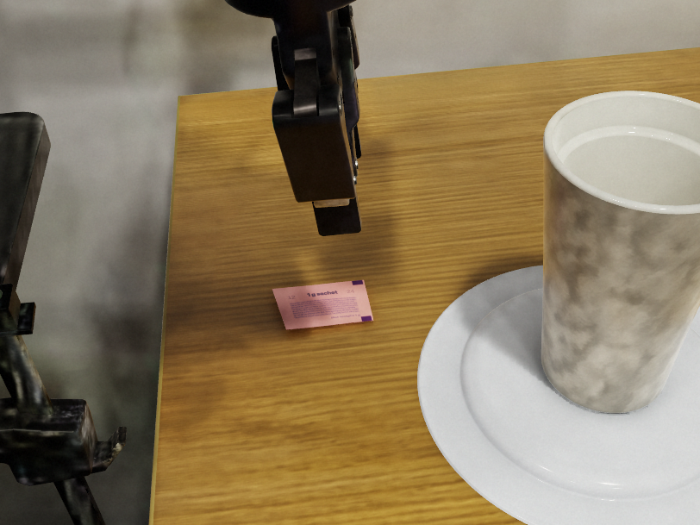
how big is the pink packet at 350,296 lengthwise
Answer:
54 mm
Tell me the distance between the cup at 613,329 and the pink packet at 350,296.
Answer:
176 mm
